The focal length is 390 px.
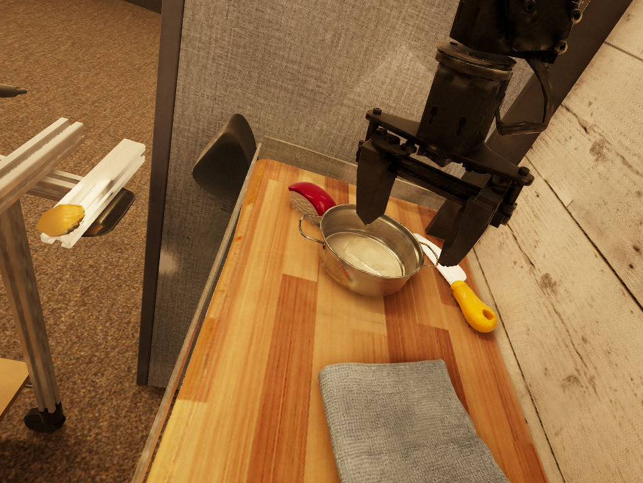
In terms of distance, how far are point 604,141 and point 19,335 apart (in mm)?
632

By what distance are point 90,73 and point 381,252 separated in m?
1.627

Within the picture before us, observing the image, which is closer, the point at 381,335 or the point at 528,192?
the point at 381,335

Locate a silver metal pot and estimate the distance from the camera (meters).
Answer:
[362,262], 0.363 meters

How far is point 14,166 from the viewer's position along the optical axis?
0.332 meters

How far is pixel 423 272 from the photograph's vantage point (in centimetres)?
38.2

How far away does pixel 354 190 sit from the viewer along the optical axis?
45.7 centimetres

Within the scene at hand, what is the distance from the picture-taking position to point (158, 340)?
682mm

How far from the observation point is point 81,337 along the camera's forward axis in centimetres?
79.0

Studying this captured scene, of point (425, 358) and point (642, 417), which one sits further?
point (425, 358)

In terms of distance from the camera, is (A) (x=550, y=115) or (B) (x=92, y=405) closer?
(A) (x=550, y=115)

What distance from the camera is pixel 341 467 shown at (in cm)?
21.2

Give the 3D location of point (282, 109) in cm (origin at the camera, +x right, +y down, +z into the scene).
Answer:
(-4.2, -14.8, 44.8)

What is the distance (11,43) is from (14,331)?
1.310 meters

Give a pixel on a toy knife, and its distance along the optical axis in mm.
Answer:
[473, 308], 340 mm

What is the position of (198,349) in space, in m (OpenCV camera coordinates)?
(-0.076, 0.068, 0.253)

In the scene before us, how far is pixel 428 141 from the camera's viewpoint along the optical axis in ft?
0.681

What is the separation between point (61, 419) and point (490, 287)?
67.2 cm

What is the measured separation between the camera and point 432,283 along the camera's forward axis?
372mm
